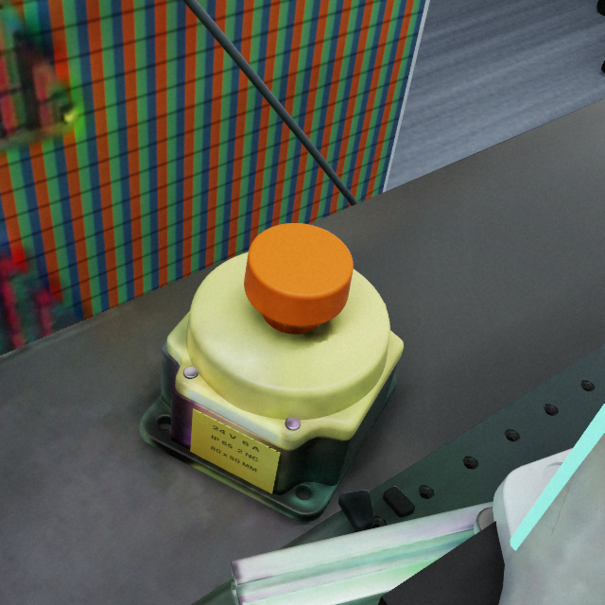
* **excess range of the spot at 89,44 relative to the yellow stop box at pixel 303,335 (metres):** 0.554
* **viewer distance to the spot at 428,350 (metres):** 0.410
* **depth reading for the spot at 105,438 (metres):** 0.355
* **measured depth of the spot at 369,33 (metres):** 1.140
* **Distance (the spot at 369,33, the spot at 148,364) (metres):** 0.863
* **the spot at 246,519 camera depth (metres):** 0.337
